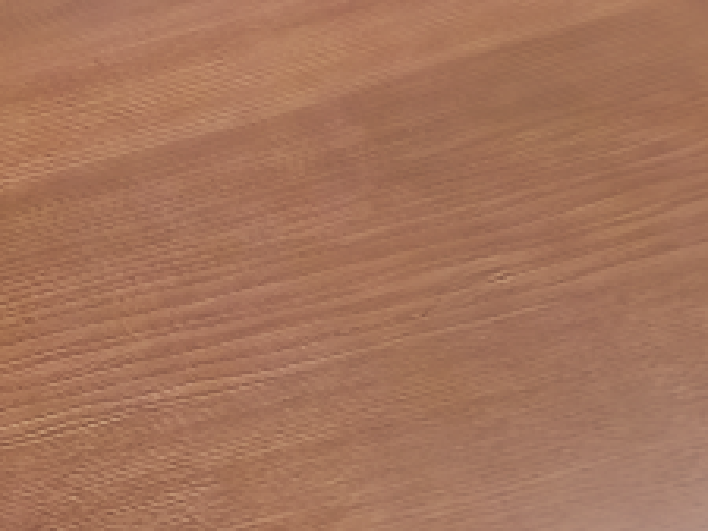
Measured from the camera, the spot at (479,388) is 0.236 m away.
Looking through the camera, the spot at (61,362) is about 0.199 m away.
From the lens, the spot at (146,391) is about 0.204 m away.
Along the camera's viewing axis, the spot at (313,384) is 0.221 m out.
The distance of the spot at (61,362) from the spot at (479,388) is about 0.143 m.
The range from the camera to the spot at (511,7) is 0.305 m.
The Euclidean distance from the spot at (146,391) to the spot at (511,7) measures 0.216 m.
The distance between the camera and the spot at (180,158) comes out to 0.243 m.
